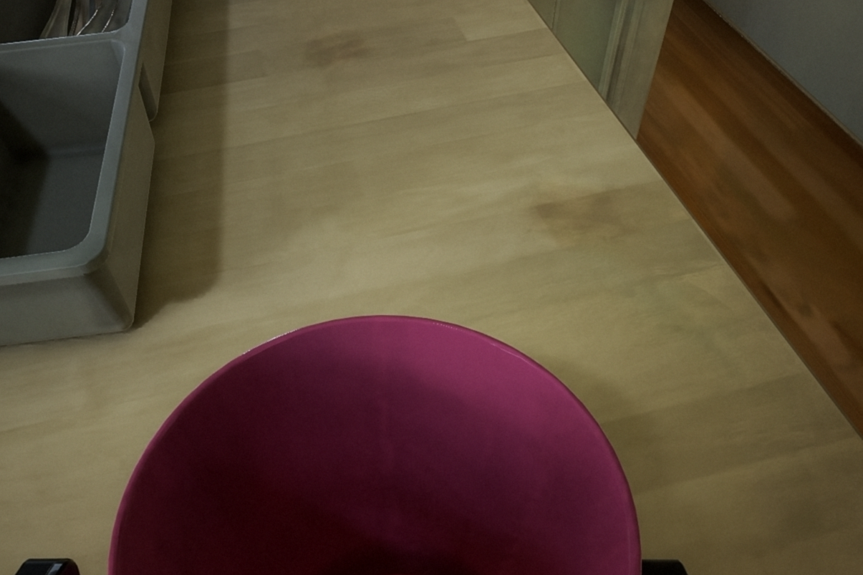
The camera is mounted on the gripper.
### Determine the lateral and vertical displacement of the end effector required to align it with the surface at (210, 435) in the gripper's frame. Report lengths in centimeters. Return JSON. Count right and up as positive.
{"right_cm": -2.6, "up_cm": 1.7}

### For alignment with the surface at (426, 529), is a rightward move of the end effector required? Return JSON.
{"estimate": true}

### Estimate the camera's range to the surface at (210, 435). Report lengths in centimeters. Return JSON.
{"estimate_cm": 12.9}

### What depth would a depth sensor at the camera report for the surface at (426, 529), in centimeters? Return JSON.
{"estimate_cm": 17.8}

